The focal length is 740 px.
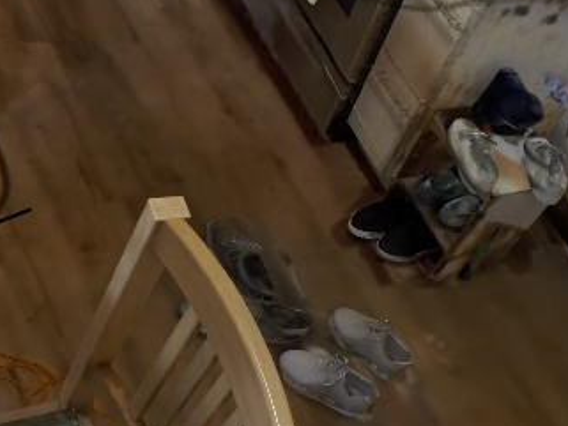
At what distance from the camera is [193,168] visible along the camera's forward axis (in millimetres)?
2122

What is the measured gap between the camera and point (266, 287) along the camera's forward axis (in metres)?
1.90

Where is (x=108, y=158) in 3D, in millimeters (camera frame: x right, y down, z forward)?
(-431, -131, 2063)

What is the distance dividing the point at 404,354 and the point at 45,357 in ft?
2.69

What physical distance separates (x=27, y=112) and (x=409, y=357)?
116.0cm

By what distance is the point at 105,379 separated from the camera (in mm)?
1079

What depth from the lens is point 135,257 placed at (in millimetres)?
921

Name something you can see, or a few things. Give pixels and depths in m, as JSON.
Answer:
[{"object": "light grey shoe", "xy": [363, 345], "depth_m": 1.830}]

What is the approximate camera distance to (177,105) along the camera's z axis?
225.9 cm

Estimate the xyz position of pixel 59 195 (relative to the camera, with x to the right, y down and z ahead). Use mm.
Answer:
(-523, -32, 1945)

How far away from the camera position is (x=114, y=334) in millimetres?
1042

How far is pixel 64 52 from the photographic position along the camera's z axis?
2263mm

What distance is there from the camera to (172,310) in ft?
5.97
